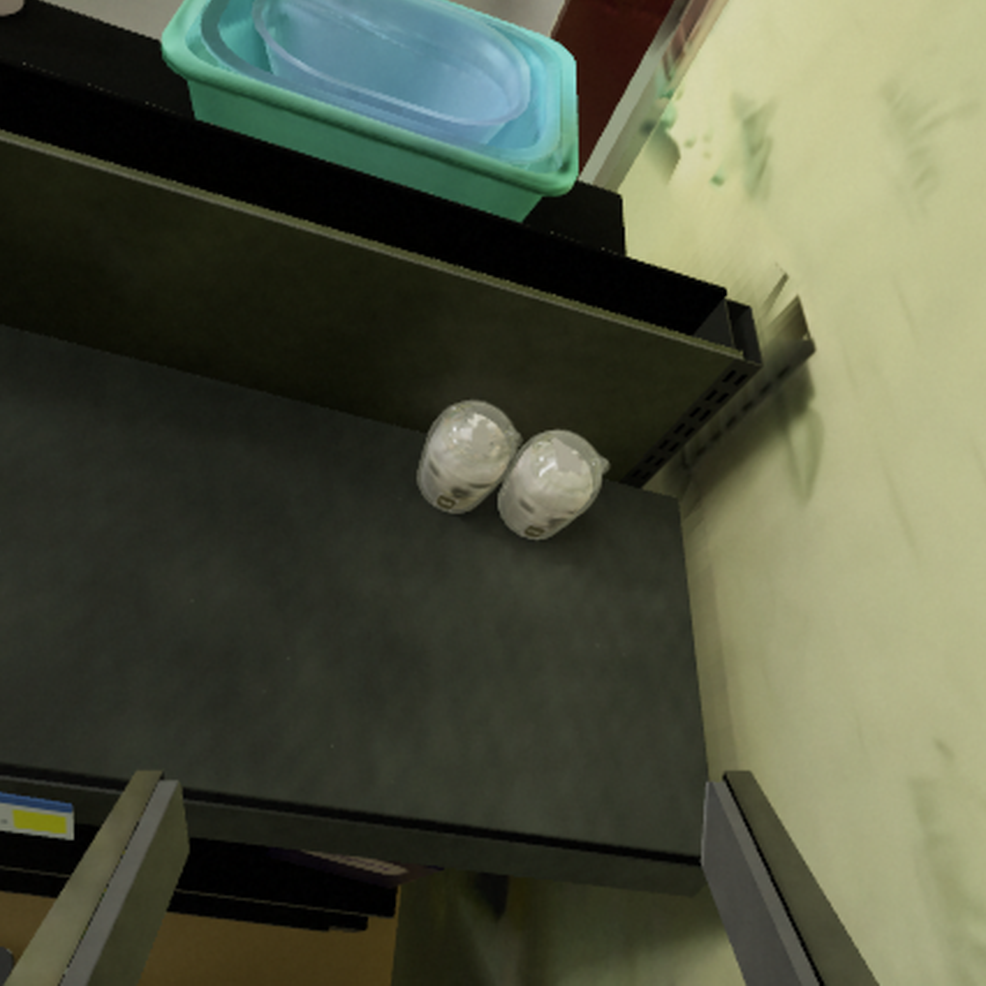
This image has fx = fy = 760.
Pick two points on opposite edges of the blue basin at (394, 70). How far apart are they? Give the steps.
True size ~ 26.5 cm
Edges: (252, 2), (529, 95)
Size in pixels = sqrt((529 - 252)**2 + (95 - 2)**2) = 292 px
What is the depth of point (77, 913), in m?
0.093
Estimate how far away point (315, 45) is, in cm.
78.1
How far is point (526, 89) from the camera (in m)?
0.731
